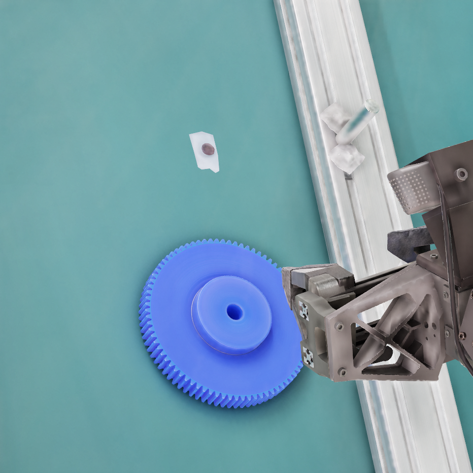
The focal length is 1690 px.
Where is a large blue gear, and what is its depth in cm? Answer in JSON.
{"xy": [217, 352], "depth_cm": 115.5}
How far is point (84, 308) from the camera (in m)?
1.15
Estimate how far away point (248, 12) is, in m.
1.33
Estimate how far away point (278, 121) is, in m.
1.29
